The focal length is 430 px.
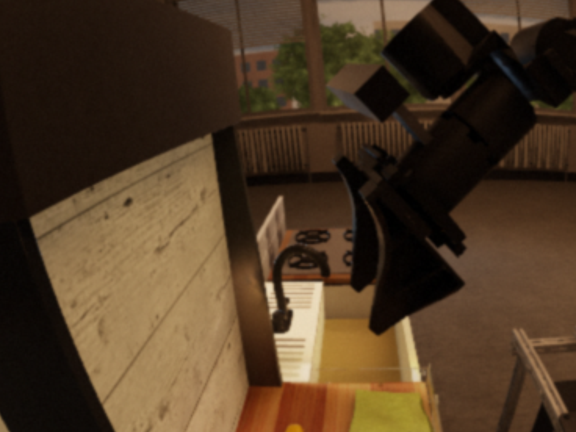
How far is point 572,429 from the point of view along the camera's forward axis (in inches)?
15.63

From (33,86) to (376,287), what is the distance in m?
0.246

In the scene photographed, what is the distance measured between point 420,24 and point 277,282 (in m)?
0.491

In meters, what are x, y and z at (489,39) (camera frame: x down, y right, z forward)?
(-0.126, 0.139, 0.259)

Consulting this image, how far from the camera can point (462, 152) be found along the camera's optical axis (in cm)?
27.8

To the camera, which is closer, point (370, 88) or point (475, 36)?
point (370, 88)

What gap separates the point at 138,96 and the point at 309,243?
841 millimetres

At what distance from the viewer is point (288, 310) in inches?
28.79

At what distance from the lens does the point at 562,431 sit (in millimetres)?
407

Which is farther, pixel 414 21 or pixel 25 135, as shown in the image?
pixel 414 21

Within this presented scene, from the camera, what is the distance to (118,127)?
20.1cm

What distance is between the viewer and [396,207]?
255 millimetres

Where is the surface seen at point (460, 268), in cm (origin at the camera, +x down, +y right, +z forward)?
(24.7, 88.3, 203.7)

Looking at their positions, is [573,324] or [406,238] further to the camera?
[573,324]

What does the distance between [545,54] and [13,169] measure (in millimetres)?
302

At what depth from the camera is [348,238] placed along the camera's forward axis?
1.035m

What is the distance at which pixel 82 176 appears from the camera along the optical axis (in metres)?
0.169
